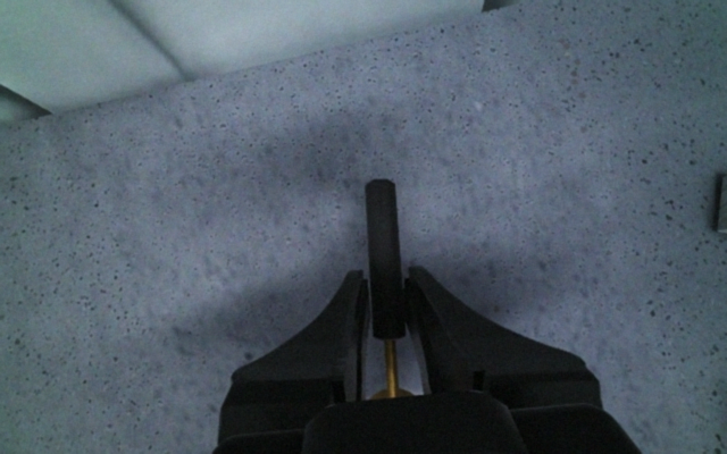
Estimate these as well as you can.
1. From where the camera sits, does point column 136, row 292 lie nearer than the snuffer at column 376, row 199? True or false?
false
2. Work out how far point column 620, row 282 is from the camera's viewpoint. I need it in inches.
I'd say 6.4 inches.
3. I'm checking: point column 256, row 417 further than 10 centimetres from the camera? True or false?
false
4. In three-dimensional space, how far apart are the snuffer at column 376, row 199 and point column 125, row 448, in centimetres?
Just about 16.0 centimetres.
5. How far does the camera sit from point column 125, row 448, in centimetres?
The camera is 15.4 centimetres from point column 125, row 448.
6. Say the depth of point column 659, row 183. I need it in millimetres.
Maybe 170 millimetres.
